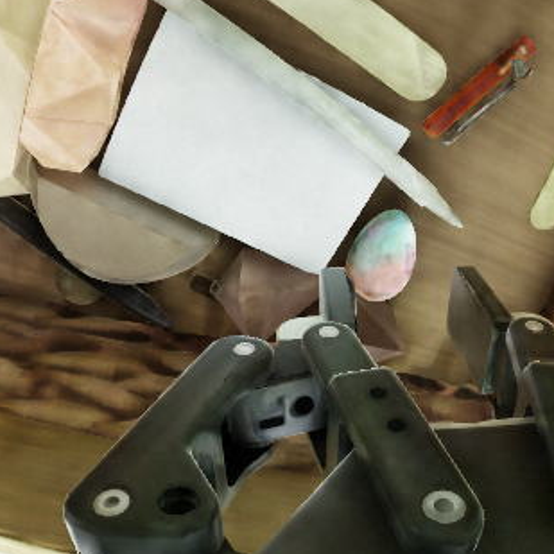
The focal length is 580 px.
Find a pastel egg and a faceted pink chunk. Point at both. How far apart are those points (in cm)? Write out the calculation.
Pastel egg: at (377, 264), depth ≈ 19.8 cm
Faceted pink chunk: at (110, 18), depth ≈ 15.1 cm
Gap across the image ≈ 11.0 cm
Depth gap = 19.8 - 15.1 = 4.7 cm
Distance = √(gap across the image² + depth gap²) = √(11.0² + 4.7²) = 12.0 cm
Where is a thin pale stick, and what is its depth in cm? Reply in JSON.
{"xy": [357, 140], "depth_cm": 17.2}
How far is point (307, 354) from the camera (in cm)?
12.0
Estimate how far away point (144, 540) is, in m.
0.075
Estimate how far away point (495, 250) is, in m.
0.214
